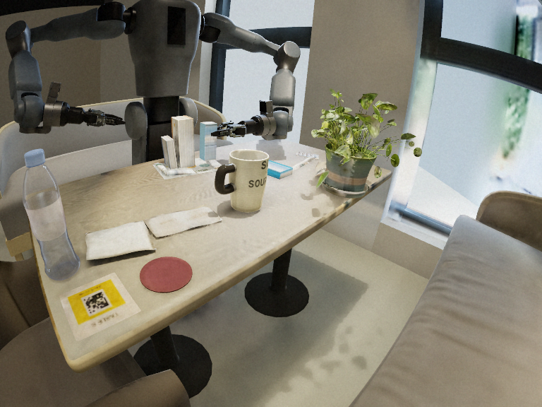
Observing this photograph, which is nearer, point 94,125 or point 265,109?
point 94,125

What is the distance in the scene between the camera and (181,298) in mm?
378

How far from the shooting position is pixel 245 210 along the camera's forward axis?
632 mm

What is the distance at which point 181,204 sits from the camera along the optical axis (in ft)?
2.110

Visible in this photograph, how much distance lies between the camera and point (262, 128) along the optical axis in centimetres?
91.3

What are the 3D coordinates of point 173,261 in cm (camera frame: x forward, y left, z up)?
(44.6, 16.8, -10.0)

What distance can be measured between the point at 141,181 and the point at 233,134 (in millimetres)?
319

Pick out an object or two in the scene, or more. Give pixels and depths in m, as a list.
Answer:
- red round coaster (173,275): 0.416 m
- clear plastic water bottle (46,230): 0.313 m
- mug (255,170): 0.585 m
- flat off-white packet (186,221): 0.563 m
- white napkin (118,241): 0.467 m
- green potted plant (347,177): 0.748 m

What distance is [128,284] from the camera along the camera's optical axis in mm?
384

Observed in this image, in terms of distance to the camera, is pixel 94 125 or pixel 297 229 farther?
pixel 94 125

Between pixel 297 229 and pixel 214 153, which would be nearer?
pixel 297 229

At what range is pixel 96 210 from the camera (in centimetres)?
57.3

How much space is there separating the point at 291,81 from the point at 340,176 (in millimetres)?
487

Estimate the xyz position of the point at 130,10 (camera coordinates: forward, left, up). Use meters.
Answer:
(0.685, 0.476, 0.650)

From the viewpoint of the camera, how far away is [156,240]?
1.641 ft

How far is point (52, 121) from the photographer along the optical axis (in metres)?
0.562

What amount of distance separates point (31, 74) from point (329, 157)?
0.931 m

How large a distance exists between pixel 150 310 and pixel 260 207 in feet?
1.232
